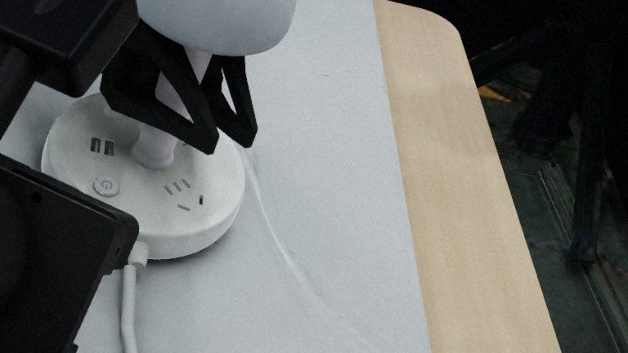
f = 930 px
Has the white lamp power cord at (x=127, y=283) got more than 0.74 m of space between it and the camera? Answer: no
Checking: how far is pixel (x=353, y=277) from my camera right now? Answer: around 0.568 m
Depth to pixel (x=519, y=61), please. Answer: around 1.728 m
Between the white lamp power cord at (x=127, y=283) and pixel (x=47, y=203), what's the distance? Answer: around 0.188 m
